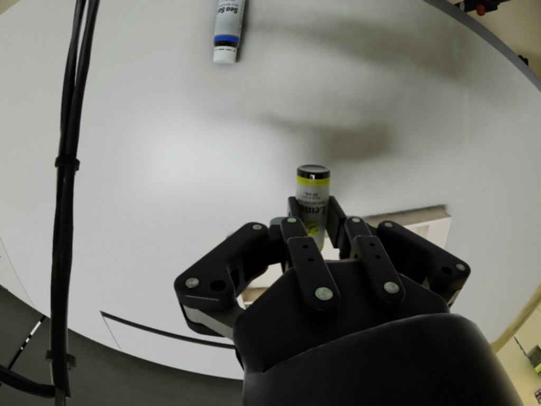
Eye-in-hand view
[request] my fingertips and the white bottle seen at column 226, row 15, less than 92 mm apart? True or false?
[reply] False
